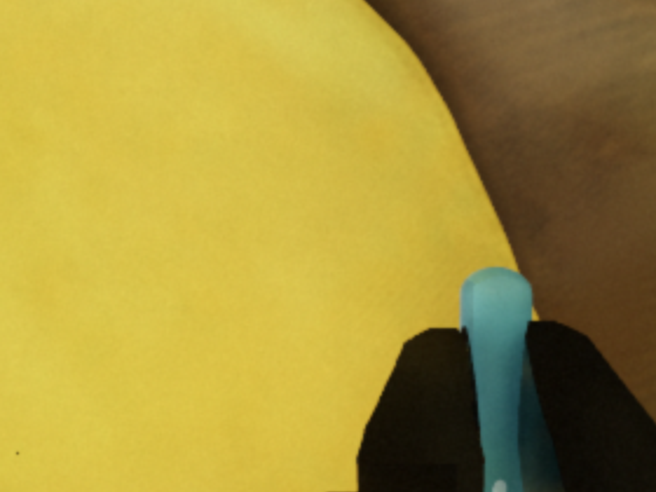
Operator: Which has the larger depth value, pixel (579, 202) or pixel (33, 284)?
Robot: pixel (33, 284)
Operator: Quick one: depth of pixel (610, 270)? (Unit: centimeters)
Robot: 13.6 cm
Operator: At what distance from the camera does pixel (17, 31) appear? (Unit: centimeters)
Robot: 15.7 cm
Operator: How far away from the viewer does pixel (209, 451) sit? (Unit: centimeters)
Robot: 15.6 cm
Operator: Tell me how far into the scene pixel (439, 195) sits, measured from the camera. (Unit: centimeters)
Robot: 14.1 cm
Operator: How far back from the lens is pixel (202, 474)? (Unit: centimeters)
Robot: 15.6 cm
